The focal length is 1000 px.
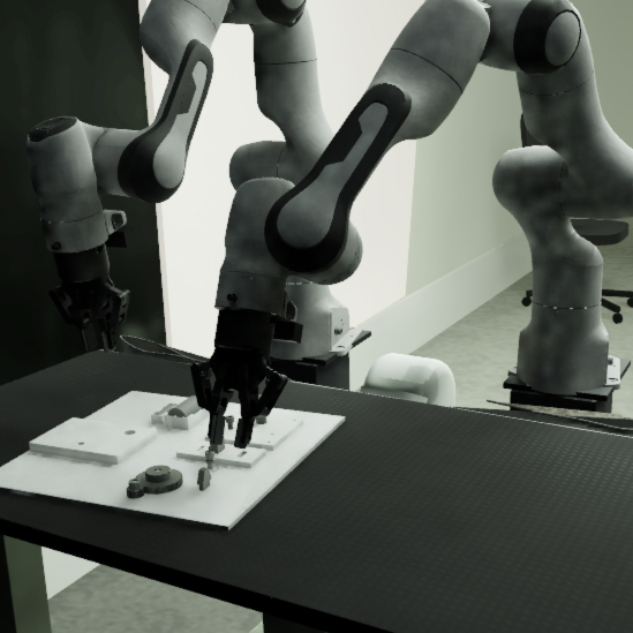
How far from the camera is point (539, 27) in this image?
49.87 inches

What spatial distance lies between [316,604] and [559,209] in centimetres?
80.4

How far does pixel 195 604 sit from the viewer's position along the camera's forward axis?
279.2 cm

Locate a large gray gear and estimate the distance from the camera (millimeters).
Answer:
(165, 482), 1301 millimeters

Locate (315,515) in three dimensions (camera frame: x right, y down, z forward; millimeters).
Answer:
(-1, 246, 1232)

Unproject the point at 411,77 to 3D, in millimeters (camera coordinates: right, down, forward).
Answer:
(117, -295, 1244)

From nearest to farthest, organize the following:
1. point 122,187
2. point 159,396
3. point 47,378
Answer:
point 122,187
point 159,396
point 47,378

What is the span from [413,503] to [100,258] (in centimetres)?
57.9

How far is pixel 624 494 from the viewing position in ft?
4.141

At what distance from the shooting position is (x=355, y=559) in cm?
112.4

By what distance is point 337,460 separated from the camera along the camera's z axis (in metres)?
1.393

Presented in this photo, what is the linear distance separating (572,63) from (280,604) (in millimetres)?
843

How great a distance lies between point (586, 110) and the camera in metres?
1.454

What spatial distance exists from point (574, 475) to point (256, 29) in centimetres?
90.0

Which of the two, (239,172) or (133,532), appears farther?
(239,172)

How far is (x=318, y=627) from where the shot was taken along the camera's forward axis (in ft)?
3.394

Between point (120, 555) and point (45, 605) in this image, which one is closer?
point (120, 555)

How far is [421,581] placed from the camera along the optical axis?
1073 millimetres
